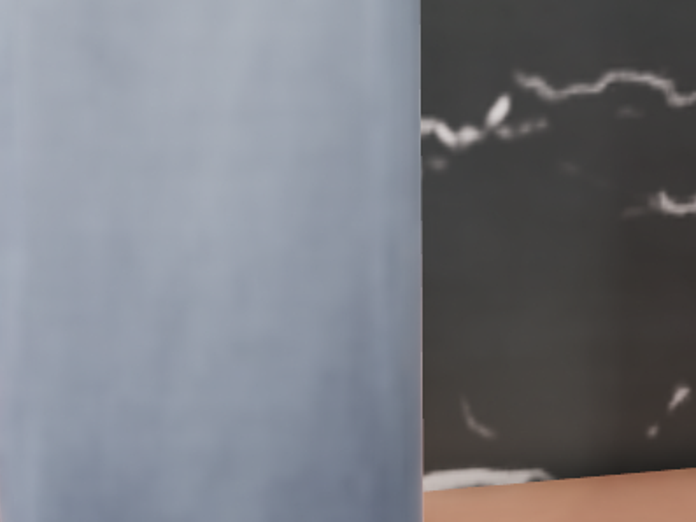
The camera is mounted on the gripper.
1. Find the depth of the point at [81, 7]. I need it in m. Roughly is fine. Number only.
0.08
2. Of the point at [416, 118] and the point at [591, 7], which sits deeper in the scene?
point at [591, 7]
3. Which one is deeper in the image, the point at [353, 233] or the point at [567, 384]?
point at [567, 384]
4. Estimate depth: the point at [120, 165]. I need it in m. Roughly is fine. Number only.
0.08
